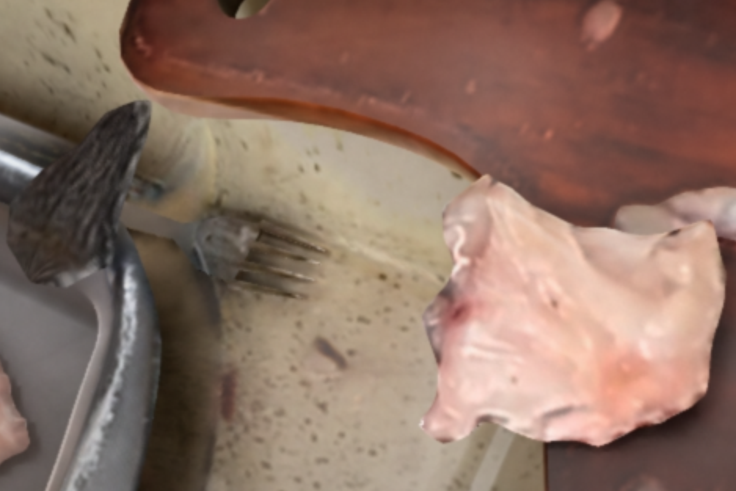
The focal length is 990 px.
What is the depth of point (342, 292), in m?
0.35
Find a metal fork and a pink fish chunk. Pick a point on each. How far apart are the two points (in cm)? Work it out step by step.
Metal fork: pixel (204, 247), depth ≈ 36.7 cm
Pink fish chunk: pixel (548, 336), depth ≈ 19.3 cm
Difference across the image ≈ 8.4 cm
Depth difference = 36.7 − 19.3 = 17.4 cm
Total distance = √(difference across the image² + depth difference²) = √(8.4² + 17.4²) = 19.3 cm
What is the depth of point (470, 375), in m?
0.20
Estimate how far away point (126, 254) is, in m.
0.31
